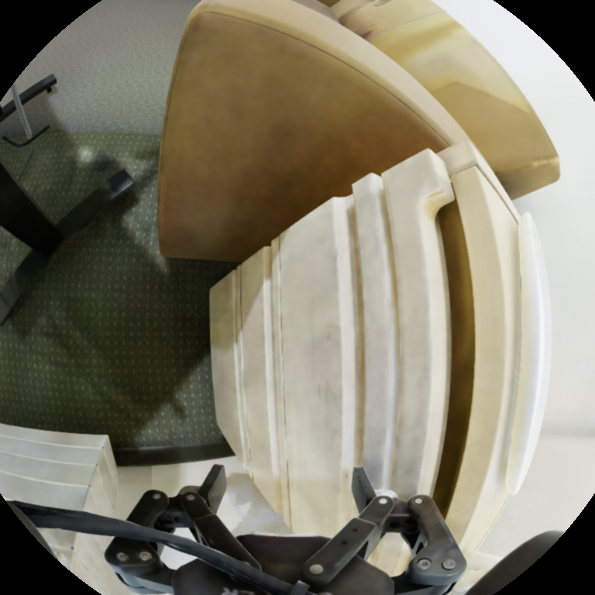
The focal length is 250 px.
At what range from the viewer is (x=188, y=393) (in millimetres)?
658

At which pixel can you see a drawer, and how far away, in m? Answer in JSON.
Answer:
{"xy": [263, 396], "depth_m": 0.296}

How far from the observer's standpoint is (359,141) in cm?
20.7

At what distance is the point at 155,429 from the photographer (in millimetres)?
584

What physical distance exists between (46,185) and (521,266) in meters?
1.086

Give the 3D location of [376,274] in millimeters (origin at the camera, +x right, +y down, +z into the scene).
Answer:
(47, -14, 141)

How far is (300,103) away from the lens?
0.520 feet

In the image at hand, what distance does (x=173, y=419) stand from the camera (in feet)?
2.030

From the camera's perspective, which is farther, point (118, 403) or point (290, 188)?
point (118, 403)

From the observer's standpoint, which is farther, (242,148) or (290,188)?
(290,188)

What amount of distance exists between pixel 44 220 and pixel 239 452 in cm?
66.6

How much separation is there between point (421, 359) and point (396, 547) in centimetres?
14.2

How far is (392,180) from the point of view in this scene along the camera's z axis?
0.415ft

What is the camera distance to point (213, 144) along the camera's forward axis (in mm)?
204

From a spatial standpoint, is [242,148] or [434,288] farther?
[242,148]

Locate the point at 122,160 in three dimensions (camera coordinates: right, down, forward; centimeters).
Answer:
(-59.8, -46.6, 59.3)

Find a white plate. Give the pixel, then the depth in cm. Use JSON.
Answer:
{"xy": [524, 448], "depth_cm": 7.6}

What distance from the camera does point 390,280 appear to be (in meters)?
0.137

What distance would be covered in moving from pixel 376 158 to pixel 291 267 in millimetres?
158
